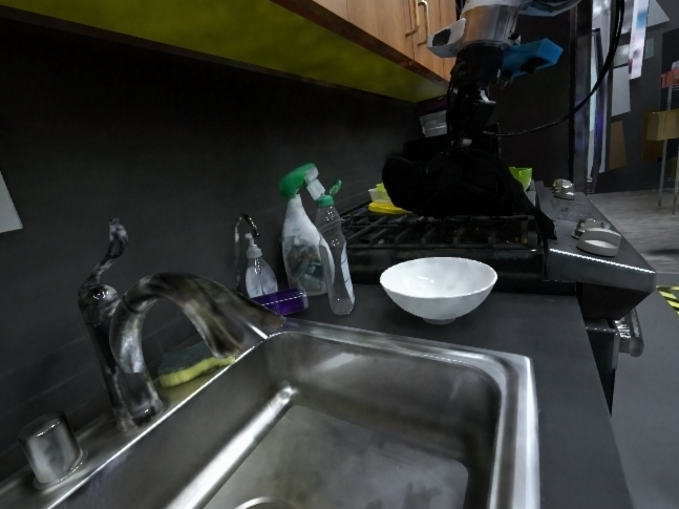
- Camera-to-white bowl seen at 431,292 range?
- 0.583 m
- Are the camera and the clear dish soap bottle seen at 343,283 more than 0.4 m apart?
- Yes
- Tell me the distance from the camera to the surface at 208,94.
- 0.629 m
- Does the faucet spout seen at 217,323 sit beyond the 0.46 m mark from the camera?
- No
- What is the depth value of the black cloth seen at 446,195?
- 0.644 m
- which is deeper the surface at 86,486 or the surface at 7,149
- The surface at 7,149
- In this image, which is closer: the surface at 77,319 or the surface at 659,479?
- The surface at 77,319
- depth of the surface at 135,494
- 0.364 m
